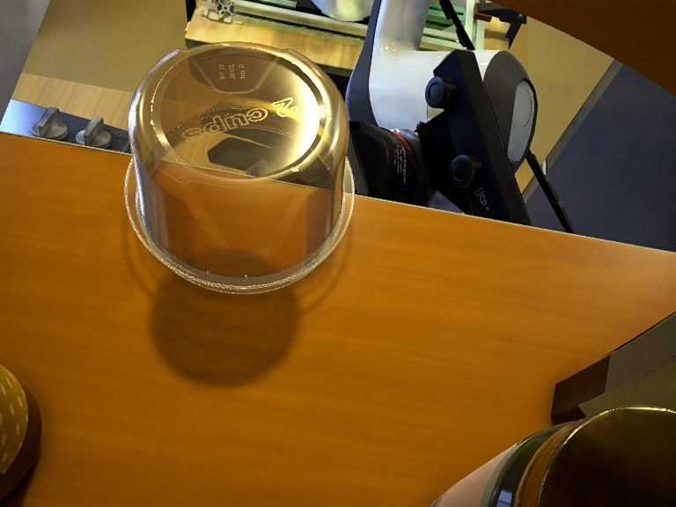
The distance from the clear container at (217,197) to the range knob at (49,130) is 82.6 cm.
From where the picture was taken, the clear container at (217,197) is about 25.8 cm away.
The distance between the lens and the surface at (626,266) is 35.3 cm.
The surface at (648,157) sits 73.2 cm from the camera.
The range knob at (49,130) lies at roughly 96.6 cm from the camera.
